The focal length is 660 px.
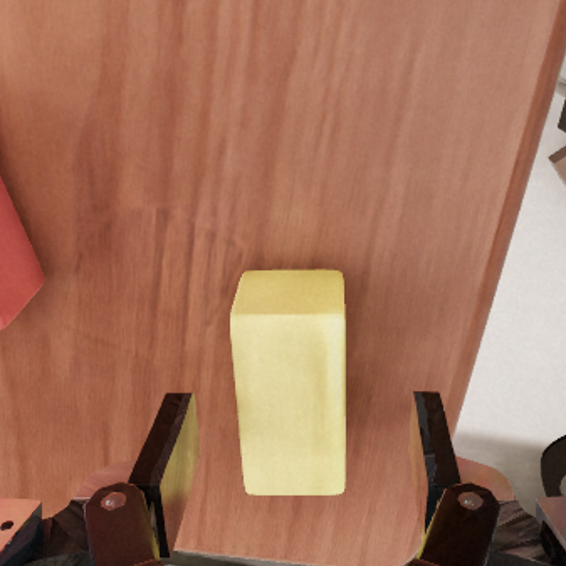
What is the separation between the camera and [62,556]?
0.130 metres

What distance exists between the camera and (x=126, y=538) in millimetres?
125

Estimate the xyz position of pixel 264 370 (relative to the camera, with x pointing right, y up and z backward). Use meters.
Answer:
(-0.005, -0.023, -0.173)

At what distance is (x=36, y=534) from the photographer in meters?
0.129

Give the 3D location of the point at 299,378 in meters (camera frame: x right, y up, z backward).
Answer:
(0.005, -0.025, -0.174)

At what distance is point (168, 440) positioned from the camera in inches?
6.12

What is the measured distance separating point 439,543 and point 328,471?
0.069 metres

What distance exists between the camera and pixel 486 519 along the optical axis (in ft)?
0.406

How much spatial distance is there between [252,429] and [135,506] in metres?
0.053

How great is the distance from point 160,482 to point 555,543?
0.080 m

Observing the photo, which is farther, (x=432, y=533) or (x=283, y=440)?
(x=283, y=440)

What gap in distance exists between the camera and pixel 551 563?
0.120 meters

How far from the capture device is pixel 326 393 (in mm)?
175

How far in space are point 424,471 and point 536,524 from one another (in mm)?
26

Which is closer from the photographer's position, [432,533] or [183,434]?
[432,533]

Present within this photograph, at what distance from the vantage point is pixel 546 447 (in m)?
1.130
